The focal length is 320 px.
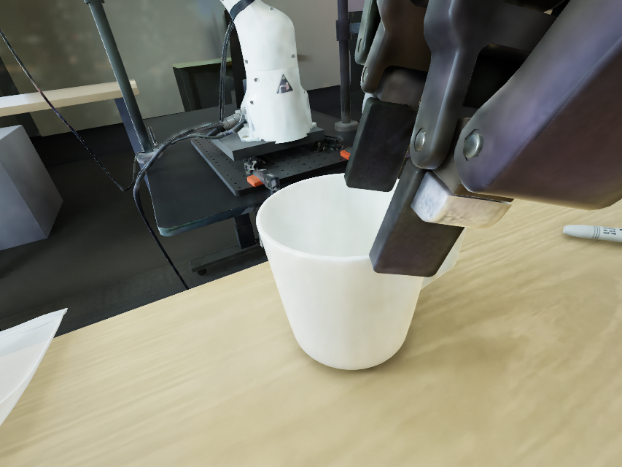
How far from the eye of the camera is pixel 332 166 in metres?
0.68

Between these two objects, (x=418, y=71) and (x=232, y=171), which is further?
(x=232, y=171)

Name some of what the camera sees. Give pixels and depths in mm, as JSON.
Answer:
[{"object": "pen", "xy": [581, 233], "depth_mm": 271}]

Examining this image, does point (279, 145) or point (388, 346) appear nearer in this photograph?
point (388, 346)

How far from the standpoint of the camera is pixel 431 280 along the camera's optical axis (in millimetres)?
213

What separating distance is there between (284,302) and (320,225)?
64 mm

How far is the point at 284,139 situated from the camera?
68.9 cm

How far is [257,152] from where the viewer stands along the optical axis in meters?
0.68

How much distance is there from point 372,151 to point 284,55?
23.16 inches

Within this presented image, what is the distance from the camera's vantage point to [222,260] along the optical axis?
160.3 centimetres

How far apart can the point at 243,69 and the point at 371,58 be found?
4.410 feet

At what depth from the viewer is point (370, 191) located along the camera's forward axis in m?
0.21

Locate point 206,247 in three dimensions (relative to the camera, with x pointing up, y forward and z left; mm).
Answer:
(-83, 1857, 603)

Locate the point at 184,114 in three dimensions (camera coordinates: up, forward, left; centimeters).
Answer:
(49.6, 133.7, 52.9)

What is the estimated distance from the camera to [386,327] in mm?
164

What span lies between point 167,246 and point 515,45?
2.05m

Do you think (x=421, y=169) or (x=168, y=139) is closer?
(x=421, y=169)

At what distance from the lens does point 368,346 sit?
16.9cm
